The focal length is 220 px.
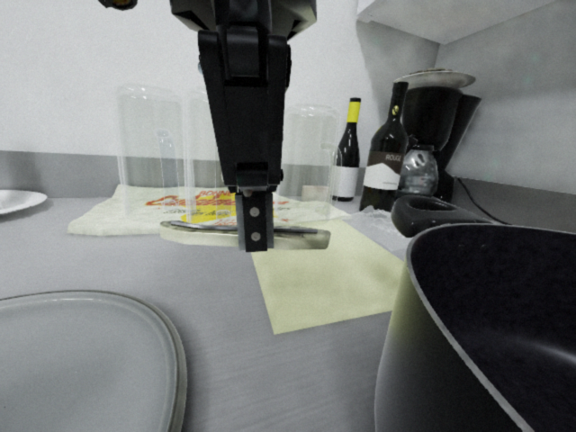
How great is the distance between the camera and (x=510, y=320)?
181mm

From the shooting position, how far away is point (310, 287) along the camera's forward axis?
0.237 meters

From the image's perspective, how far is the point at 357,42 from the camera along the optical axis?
61.5 centimetres

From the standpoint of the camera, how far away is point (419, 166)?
1.902ft

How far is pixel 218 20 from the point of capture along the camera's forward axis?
0.081m

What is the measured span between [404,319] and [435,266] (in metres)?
0.098

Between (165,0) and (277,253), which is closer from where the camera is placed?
(277,253)

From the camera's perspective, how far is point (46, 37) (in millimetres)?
417

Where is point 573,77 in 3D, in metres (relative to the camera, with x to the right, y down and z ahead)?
(0.594, -0.287, 0.453)

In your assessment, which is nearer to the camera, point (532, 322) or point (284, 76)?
point (284, 76)

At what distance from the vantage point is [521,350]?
174mm

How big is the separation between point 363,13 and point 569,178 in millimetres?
609

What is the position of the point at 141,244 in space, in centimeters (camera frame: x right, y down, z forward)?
(-20.7, 4.0, 30.8)

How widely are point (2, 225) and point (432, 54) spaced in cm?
111.7

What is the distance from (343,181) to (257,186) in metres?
0.563

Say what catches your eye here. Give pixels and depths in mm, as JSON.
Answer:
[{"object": "dark wine bottle", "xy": [385, 174], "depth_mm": 481}, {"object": "printed towel", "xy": [112, 221], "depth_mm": 365}]

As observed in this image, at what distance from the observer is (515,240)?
0.165m

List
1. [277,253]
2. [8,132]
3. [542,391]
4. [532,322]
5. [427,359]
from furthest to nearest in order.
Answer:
[8,132]
[277,253]
[532,322]
[542,391]
[427,359]
